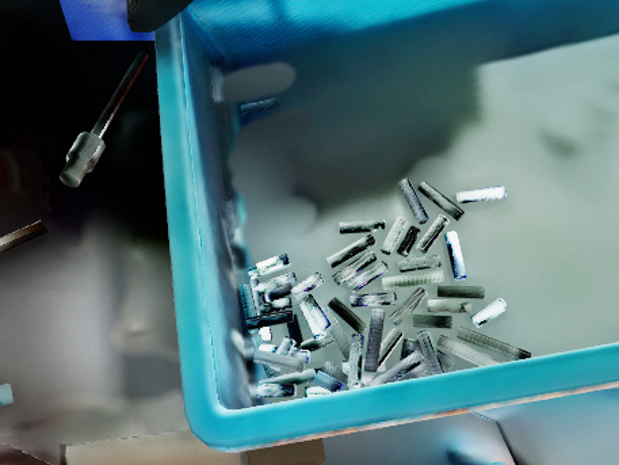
How far does the camera sit from the surface at x=165, y=37? 39.8 cm
How far away from the viewer does the surface at x=38, y=202 sit? 42.2 cm
What distance is the surface at x=352, y=160 from the camera at? 41.4 cm
Is the surface at x=256, y=332 set back farther from the camera than the surface at x=537, y=12? no
Estimate the camera's range to the surface at x=430, y=228. 38.9 cm
How far would I have to move to get from the surface at x=485, y=105 to the surface at x=165, y=37 in a straight line? 17.0 cm
